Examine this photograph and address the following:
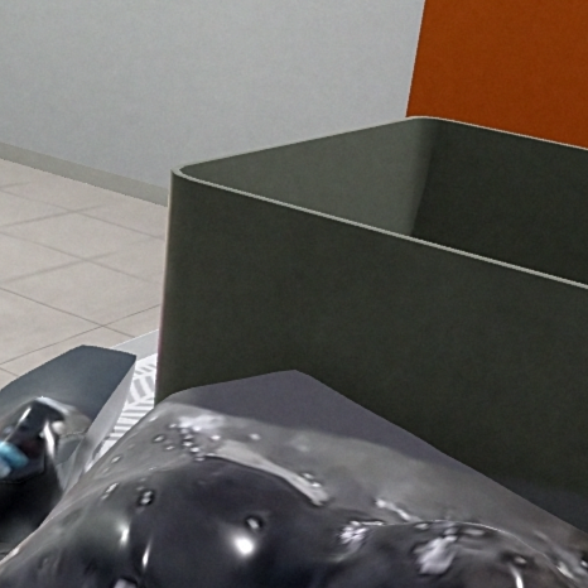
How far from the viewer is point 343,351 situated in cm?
30.6

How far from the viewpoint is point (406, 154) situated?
0.488 meters

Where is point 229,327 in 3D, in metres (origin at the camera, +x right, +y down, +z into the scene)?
(-0.020, 0.010, 0.323)

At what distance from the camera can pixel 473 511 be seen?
246 mm

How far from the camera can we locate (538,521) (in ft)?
0.828

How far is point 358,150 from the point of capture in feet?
1.455

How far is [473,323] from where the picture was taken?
287mm

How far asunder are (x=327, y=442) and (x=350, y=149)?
204mm

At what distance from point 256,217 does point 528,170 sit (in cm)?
20.8

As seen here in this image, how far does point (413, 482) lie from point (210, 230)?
0.356 ft

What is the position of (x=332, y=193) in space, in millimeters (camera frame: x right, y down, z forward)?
(15, -41, 431)

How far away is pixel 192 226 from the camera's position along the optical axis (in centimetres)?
32.2

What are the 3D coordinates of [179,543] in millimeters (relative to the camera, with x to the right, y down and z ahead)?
(-21, 45, 192)

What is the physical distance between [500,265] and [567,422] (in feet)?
0.143

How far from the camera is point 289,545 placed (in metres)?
0.200

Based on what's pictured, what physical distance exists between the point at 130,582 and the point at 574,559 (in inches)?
4.43

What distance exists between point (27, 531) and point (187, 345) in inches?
3.55

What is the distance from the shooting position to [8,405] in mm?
385
